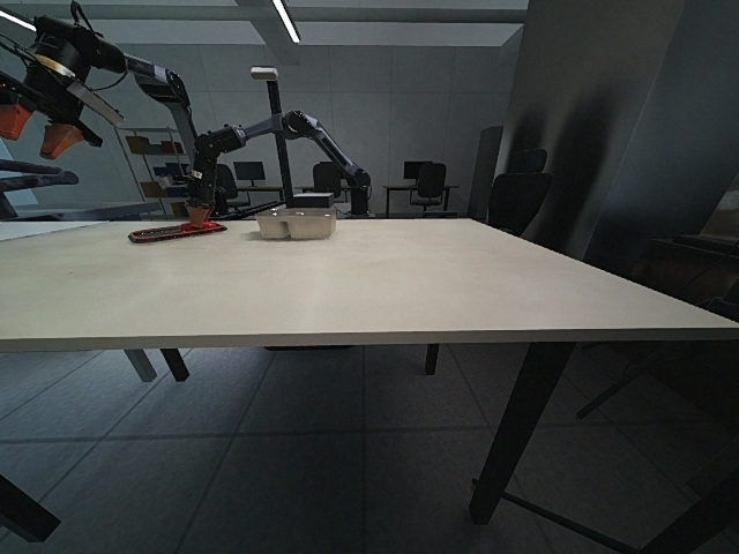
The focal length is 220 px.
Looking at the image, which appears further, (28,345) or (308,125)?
(308,125)

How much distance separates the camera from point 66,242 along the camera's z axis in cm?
58.9

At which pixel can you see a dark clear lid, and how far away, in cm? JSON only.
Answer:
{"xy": [142, 236], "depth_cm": 63.4}

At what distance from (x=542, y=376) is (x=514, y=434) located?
16.5cm

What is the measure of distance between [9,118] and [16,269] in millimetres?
265

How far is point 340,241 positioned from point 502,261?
38.1cm

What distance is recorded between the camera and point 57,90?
0.395 metres

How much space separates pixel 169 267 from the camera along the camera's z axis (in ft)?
1.396

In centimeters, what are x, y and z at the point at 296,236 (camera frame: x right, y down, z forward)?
(-20.1, -11.3, 60.5)

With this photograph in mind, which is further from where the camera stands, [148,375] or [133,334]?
[148,375]

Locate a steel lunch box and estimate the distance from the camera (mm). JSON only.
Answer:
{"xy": [303, 229], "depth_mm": 594}

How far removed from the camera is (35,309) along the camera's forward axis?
0.949 feet

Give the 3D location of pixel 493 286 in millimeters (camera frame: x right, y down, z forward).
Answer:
(194, 15, 344)

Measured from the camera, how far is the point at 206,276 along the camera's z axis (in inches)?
15.15

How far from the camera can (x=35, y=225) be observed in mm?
777

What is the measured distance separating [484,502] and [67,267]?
3.558 ft

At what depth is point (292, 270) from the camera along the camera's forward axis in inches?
16.02

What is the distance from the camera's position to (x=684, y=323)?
25.6 cm

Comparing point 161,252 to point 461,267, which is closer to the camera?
point 461,267
